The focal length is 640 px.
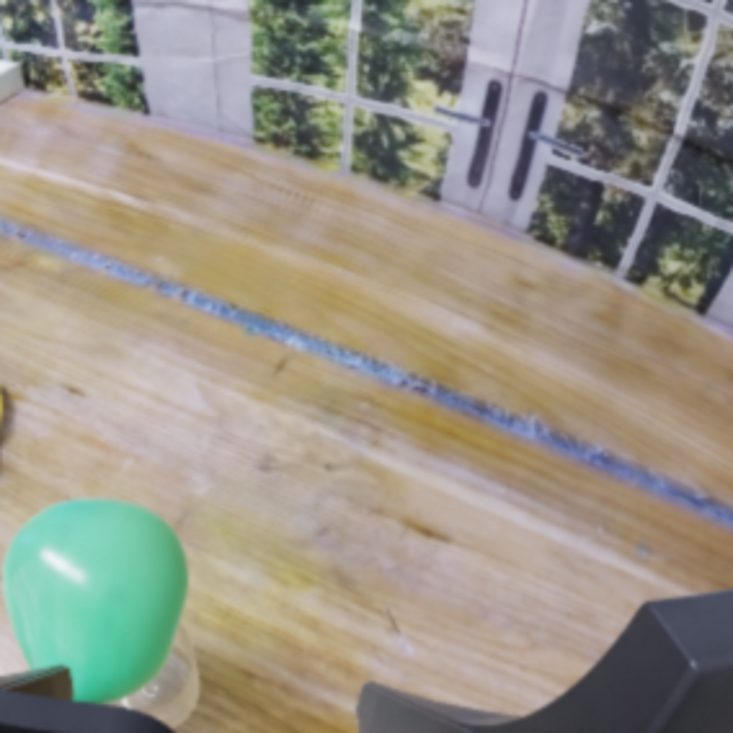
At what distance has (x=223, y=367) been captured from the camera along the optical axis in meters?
0.504

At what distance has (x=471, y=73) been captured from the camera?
584mm

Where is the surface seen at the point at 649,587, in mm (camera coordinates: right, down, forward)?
(225, 163, 445)

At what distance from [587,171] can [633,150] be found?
0.181 ft

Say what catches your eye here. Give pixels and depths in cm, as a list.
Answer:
- green rounded toy [70,579]: 17.6 cm

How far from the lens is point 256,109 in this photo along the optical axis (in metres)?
0.697

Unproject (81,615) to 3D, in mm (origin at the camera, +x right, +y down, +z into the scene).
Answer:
(-86, 79, 174)

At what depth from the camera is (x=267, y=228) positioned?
2.056 feet

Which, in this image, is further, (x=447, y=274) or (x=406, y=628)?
(x=447, y=274)

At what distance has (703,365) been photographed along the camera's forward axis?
0.616 m

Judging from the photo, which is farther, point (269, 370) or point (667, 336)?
point (667, 336)

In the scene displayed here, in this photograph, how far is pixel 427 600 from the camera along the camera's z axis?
41.1cm

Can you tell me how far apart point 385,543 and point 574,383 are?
24.2 centimetres

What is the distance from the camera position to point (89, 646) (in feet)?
0.573

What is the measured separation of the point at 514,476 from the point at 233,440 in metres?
0.218

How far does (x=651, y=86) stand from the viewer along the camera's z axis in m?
0.532

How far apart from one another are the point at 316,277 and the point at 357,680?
359 mm

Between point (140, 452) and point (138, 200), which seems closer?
point (140, 452)
